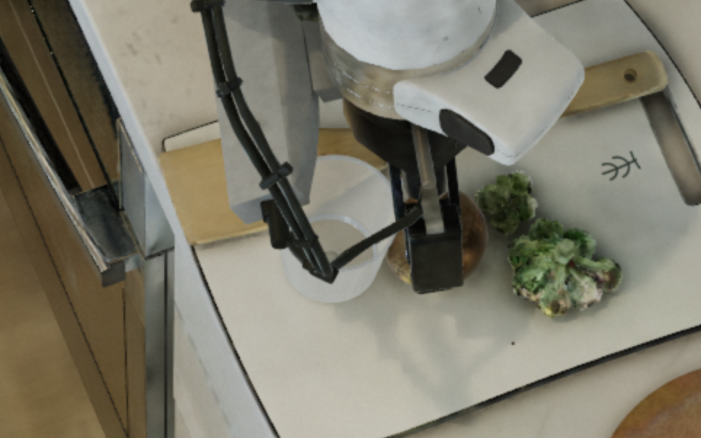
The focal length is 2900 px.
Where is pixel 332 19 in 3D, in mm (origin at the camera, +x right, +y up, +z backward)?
(-9, 96, -1400)

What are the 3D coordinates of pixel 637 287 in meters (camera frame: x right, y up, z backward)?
(0.163, -0.039, -1.641)

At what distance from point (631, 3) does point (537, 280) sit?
0.209 metres

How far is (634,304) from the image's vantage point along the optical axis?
1637 mm

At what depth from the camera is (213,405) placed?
6.206 feet

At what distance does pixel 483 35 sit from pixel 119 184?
1.646ft

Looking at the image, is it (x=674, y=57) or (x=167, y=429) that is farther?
(x=167, y=429)

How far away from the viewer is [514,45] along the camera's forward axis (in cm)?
141.8

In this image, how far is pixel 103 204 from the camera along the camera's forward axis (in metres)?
1.905

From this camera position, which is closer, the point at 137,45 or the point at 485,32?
the point at 485,32

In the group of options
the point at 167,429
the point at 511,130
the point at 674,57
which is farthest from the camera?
the point at 167,429

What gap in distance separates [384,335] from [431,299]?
35mm

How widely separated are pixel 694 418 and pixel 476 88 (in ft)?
0.992

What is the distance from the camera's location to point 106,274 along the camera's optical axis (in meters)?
1.893

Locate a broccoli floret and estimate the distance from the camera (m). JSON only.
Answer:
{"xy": [551, 261], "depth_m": 1.613}

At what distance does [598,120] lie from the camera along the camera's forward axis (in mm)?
1684

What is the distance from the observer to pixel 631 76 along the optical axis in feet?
5.567

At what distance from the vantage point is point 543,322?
162.9 cm
